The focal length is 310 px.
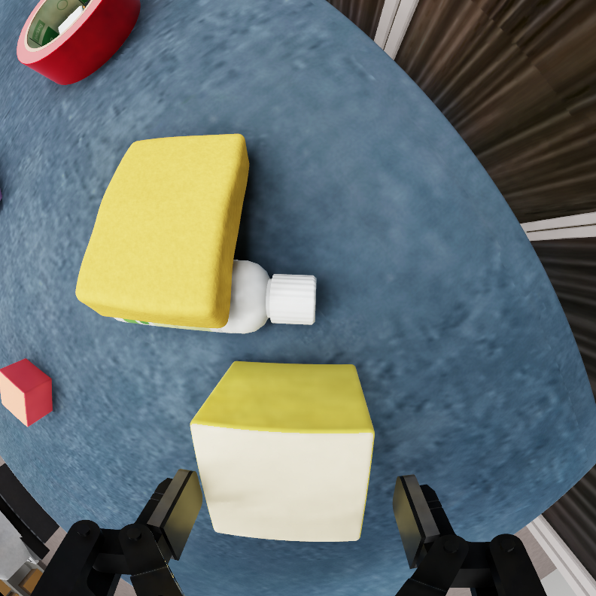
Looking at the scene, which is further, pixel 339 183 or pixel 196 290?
pixel 339 183

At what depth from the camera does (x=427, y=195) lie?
16.0 cm

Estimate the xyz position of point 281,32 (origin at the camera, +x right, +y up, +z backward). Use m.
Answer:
(-0.013, 0.167, -0.147)

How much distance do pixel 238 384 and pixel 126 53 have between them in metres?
0.240

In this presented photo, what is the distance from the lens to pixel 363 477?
11.2 centimetres

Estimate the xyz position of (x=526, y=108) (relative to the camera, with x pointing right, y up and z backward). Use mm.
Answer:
(367, 295, -336)

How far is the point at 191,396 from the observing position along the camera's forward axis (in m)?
0.191

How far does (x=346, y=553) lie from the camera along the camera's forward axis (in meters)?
0.212

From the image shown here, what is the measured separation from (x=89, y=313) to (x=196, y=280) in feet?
0.441

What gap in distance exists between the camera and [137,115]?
0.162 meters

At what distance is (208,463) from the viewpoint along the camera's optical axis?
0.377ft

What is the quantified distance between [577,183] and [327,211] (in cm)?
52.1

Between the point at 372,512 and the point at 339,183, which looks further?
the point at 372,512

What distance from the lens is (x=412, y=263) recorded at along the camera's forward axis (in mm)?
167

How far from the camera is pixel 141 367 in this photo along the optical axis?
0.190 m

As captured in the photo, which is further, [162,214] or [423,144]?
[423,144]

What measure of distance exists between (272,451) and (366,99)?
18.6 centimetres
